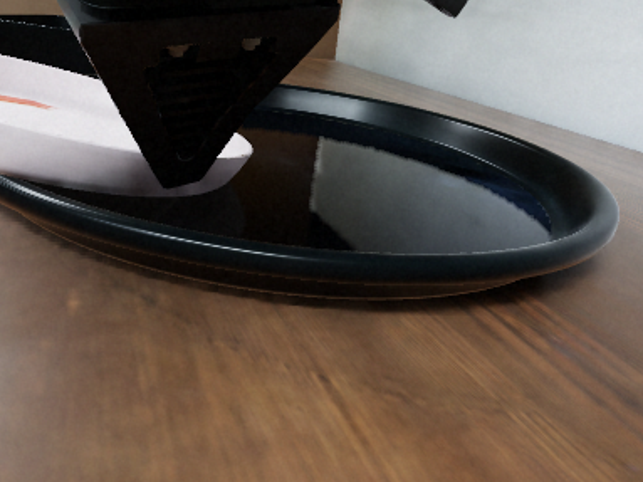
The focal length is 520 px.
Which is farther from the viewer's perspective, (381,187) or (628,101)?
(628,101)

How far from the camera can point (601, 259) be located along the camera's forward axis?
25.9cm

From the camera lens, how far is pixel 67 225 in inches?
6.23

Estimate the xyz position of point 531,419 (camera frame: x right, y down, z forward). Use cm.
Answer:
(5.5, 4.7, 14.4)

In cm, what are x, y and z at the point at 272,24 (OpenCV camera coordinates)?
(-1.2, -5.4, 12.6)

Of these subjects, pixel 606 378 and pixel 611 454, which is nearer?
pixel 611 454

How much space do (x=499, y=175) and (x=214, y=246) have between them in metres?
0.27

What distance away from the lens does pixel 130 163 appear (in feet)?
0.59

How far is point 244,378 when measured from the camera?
5.44 inches

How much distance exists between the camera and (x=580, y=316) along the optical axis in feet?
0.66

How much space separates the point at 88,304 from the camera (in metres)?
0.16

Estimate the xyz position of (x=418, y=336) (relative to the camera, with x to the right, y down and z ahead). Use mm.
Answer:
(31, 30, 171)

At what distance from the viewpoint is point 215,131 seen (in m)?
0.16

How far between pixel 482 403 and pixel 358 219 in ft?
0.39

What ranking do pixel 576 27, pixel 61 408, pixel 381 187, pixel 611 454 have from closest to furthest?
pixel 61 408 → pixel 611 454 → pixel 381 187 → pixel 576 27

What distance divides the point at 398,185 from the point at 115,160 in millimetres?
179

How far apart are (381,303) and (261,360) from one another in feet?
0.19

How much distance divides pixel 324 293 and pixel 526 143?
25.5 cm

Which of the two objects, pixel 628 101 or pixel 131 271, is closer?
pixel 131 271

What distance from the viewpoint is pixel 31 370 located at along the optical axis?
0.13 m

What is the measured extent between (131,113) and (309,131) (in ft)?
0.93

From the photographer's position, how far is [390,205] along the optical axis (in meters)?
0.28

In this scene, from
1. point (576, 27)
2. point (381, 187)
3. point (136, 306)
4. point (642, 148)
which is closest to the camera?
point (136, 306)
